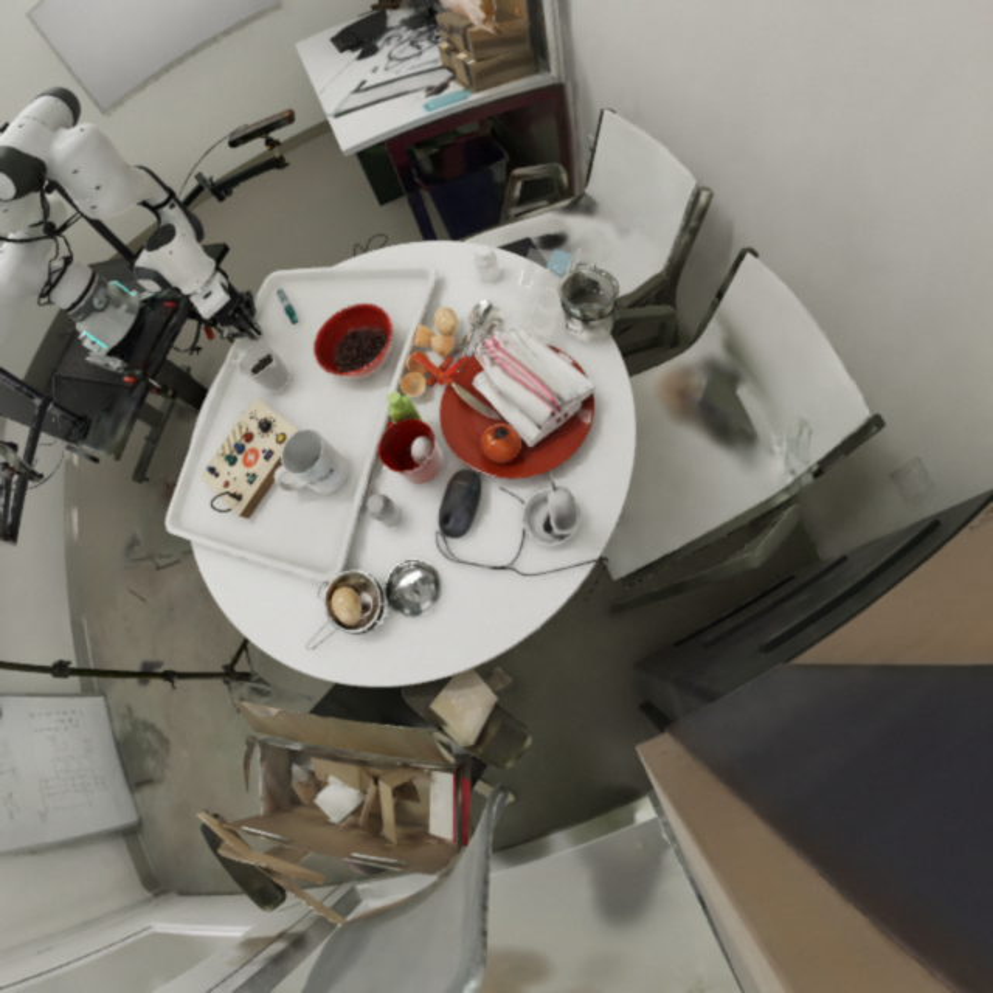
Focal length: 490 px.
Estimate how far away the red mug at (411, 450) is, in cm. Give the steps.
True span ≈ 10.2 cm
Edges: (411, 418), (411, 482)
Apparent span = 482 − 418 = 64 px
Depth = focal length × true span / apparent span = 490 × 10.2 / 64 = 78.1 cm
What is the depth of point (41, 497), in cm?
164.6
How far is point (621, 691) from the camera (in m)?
1.32
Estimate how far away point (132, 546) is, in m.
1.75
